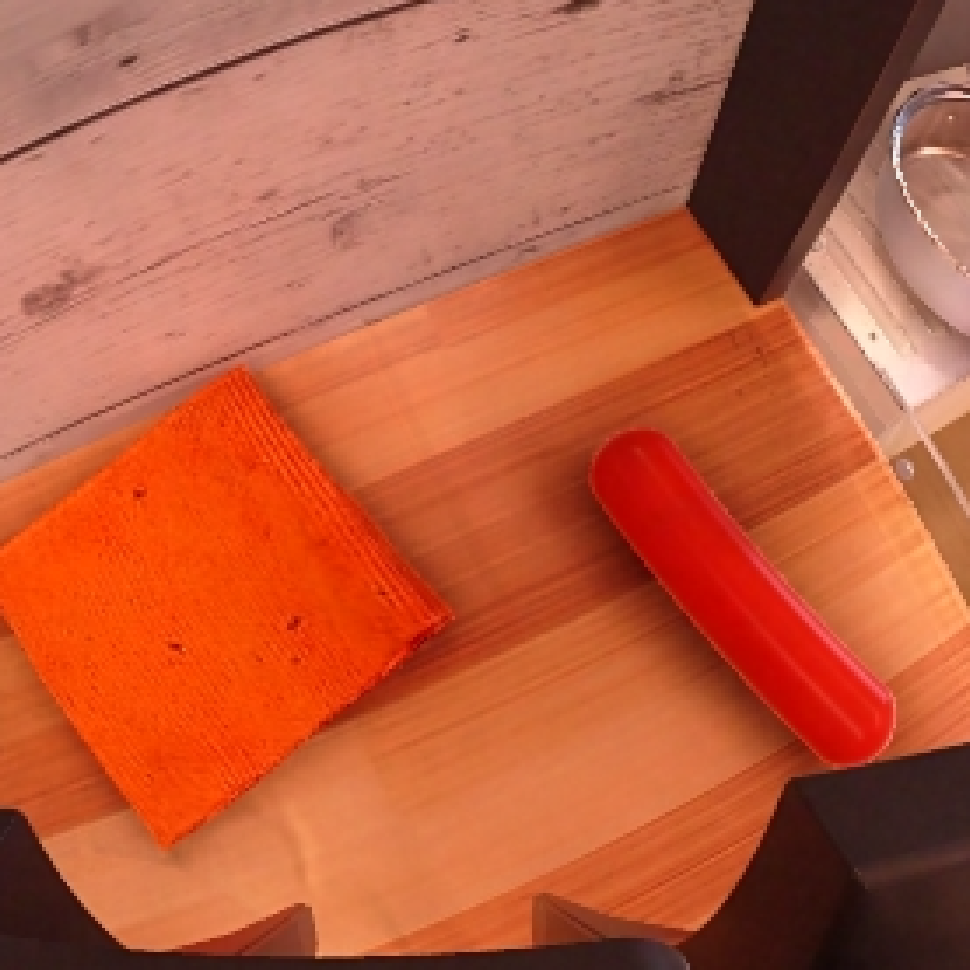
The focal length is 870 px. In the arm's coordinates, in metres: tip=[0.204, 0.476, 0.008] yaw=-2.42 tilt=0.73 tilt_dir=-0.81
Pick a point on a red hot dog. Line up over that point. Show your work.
Red hot dog: at (646, 456)
Where the gripper would land: (432, 879)
Gap right in the image ≈ 0.061 m
Gap up in the image ≈ 0.103 m
Image right, in the arm's axes = (cos(yaw), sin(yaw)) = (cos(-2.42), sin(-2.42)) = (-0.751, -0.661)
Image up, in the arm's axes = (-sin(yaw), cos(yaw)) = (0.661, -0.751)
Move = gap right · image right + gap up · image up = 0.061 · (-0.751, -0.661) + 0.103 · (0.661, -0.751) = (0.022, -0.118) m
Target = tip + move = (0.204, 0.476) + (0.022, -0.118) = (0.226, 0.358) m
Length of the move = √(0.022² + (-0.118)²) = 0.120 m
Lined up already (within 0.02 m)? 0.120 ≥ 0.02, so no
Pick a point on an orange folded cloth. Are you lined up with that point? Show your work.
Orange folded cloth: at (173, 548)
Where the gripper would land: (432, 879)
Gap right in the image ≈ -0.066 m
Gap up in the image ≈ 0.090 m
Image right, in the arm's axes = (cos(yaw), sin(yaw)) = (cos(-2.42), sin(-2.42)) = (-0.751, -0.661)
Image up, in the arm's axes = (-sin(yaw), cos(yaw)) = (0.661, -0.751)
Move = gap right · image right + gap up · image up = -0.066 · (-0.751, -0.661) + 0.090 · (0.661, -0.751) = (0.109, -0.024) m
Target = tip + move = (0.204, 0.476) + (0.109, -0.024) = (0.313, 0.452) m
Length of the move = √(0.109² + (-0.024)²) = 0.112 m
Lined up (within 0.02 m)? 0.112 ≥ 0.02, so no
